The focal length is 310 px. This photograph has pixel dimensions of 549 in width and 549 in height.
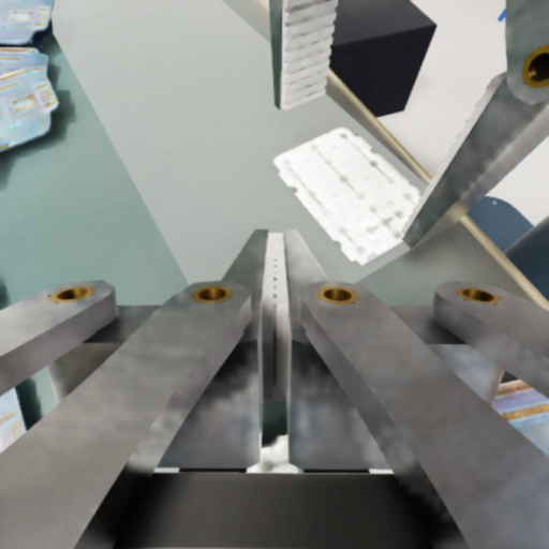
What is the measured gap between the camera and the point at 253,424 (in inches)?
1.88

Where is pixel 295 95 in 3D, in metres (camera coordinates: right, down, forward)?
(0.009, -0.077, 0.135)

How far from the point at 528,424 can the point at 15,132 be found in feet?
0.80

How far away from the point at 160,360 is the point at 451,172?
0.268ft

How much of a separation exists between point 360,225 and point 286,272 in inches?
3.03

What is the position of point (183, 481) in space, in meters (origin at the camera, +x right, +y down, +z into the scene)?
(-0.007, 0.016, 0.024)

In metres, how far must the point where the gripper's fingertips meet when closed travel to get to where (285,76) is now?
0.08

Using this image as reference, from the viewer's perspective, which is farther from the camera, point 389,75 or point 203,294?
point 389,75

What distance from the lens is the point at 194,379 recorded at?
3.0cm

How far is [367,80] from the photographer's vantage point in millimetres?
1171

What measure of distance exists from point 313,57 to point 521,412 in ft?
0.48

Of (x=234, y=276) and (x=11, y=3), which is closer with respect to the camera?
(x=234, y=276)

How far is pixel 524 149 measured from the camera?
0.248 feet

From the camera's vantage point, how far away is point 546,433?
9.5 centimetres

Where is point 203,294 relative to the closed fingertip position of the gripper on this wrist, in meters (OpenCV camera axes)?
(-0.011, 0.006, -0.060)

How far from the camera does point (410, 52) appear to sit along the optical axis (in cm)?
112.7

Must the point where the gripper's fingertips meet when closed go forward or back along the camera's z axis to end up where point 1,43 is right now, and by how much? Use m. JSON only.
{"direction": "forward", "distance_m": 0.076}

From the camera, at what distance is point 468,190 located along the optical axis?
7.9cm

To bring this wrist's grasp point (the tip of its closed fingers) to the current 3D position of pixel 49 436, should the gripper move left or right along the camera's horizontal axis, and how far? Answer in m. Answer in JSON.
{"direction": "left", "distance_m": 0.017}

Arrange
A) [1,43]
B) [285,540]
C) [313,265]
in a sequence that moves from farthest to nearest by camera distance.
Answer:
[1,43] → [313,265] → [285,540]

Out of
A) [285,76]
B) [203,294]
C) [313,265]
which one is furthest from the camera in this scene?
[285,76]

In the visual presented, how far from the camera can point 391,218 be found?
0.14 metres

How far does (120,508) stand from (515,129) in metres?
0.08

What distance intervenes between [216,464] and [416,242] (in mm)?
88

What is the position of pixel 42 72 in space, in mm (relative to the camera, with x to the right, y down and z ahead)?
(-126, -109, 169)

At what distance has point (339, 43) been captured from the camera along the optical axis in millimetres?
1027

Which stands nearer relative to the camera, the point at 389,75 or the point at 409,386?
the point at 409,386
